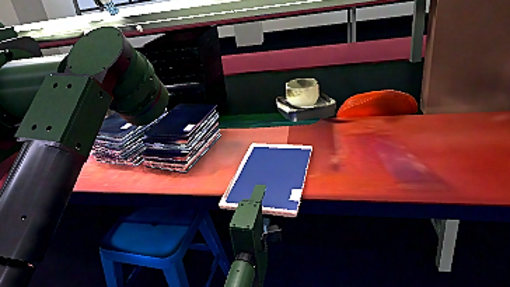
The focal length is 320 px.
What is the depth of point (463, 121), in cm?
94.4
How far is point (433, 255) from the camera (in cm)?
132.5
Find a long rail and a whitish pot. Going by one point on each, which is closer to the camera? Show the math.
Long rail: pixel (252, 2), depth ≈ 103.4 cm
Whitish pot: pixel (297, 100), depth ≈ 114.0 cm
Comparison: 103.4 < 114.0
Answer: long rail
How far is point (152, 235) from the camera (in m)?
1.065
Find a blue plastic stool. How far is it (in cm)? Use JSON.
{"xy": [136, 226], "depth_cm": 112.1}
